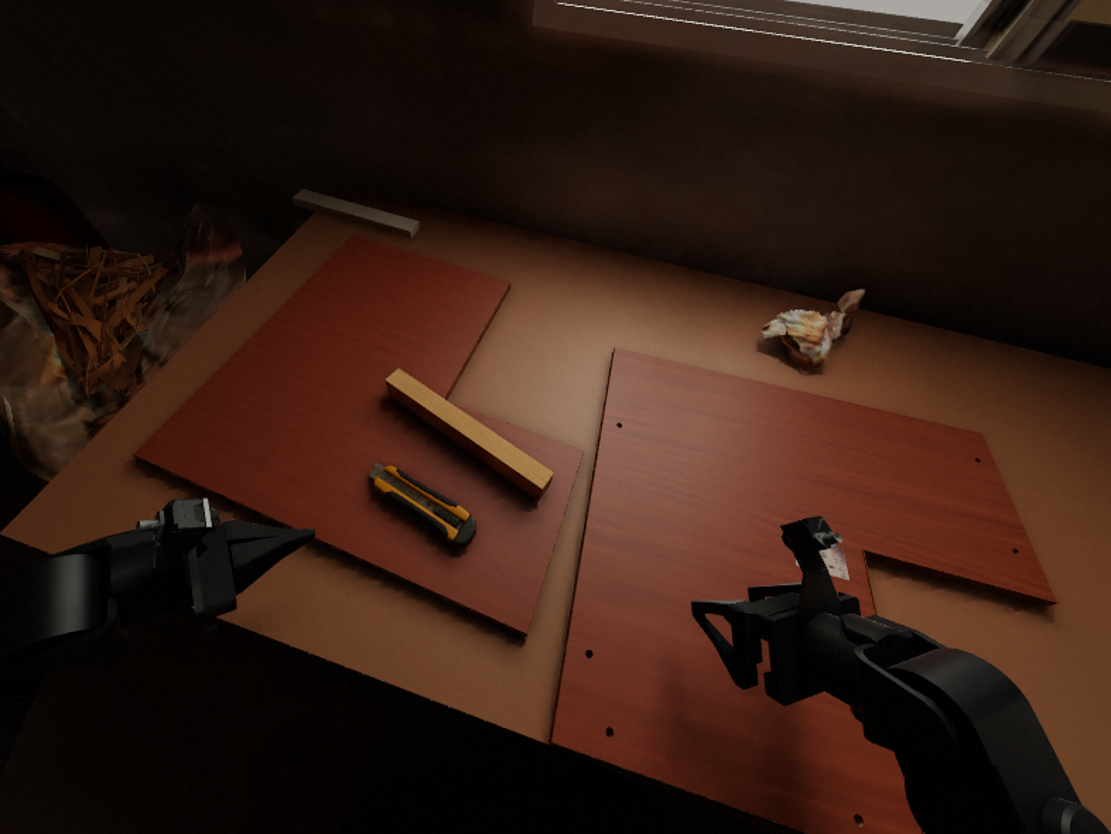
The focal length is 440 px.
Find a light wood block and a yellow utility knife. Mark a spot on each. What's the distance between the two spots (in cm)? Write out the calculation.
Light wood block: at (520, 472), depth ~ 53.4 cm
Yellow utility knife: at (438, 506), depth ~ 52.3 cm
Gap in the image plane ~ 10.6 cm
Depth gap = 53.4 - 52.3 = 1.1 cm
Straight-line distance = sqrt(gap in the image plane**2 + depth gap**2) = sqrt(10.6**2 + 1.1**2) = 10.7 cm
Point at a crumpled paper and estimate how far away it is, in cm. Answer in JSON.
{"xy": [795, 330], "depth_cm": 71.0}
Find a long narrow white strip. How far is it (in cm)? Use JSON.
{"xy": [399, 226], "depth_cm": 87.9}
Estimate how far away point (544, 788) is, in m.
0.812
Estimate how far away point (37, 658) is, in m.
0.294
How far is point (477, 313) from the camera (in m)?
0.746
